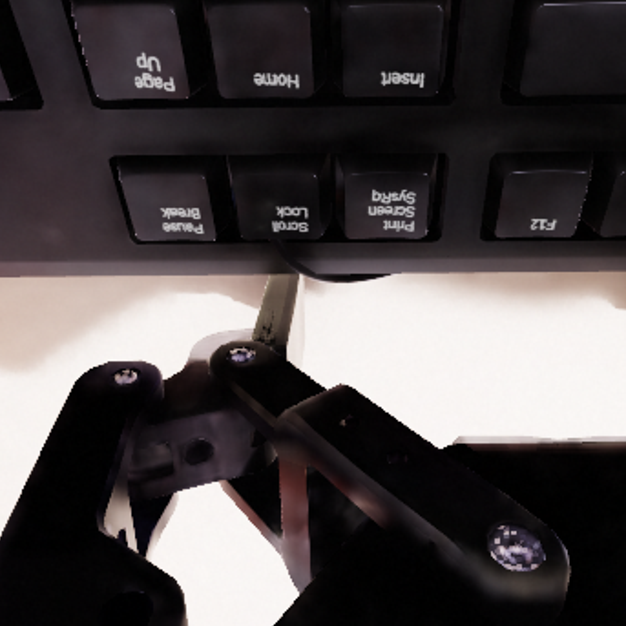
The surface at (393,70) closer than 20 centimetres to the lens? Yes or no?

Yes.

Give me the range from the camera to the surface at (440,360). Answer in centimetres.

18.4 centimetres or so.

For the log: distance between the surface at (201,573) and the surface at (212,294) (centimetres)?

Roughly 17.3 centimetres.

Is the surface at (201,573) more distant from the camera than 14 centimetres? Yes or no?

Yes.

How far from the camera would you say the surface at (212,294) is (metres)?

That's 0.168 metres.

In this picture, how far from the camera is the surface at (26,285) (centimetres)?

16.8 centimetres.

